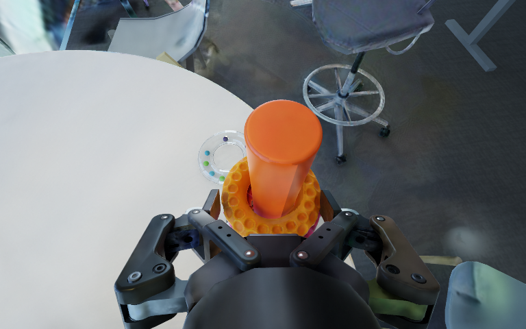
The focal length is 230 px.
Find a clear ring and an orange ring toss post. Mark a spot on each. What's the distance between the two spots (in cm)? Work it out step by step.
Clear ring: at (207, 171), depth ≈ 29.7 cm
Orange ring toss post: at (283, 147), depth ≈ 11.1 cm
Difference across the image ≈ 8.3 cm
Depth difference = 29.7 - 11.1 = 18.6 cm
Straight-line distance = √(difference across the image² + depth difference²) = √(8.3² + 18.6²) = 20.4 cm
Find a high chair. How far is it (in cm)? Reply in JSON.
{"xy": [385, 25], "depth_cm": 97.5}
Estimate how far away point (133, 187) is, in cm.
30.8
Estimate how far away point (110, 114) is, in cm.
36.3
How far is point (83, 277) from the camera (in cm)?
26.0
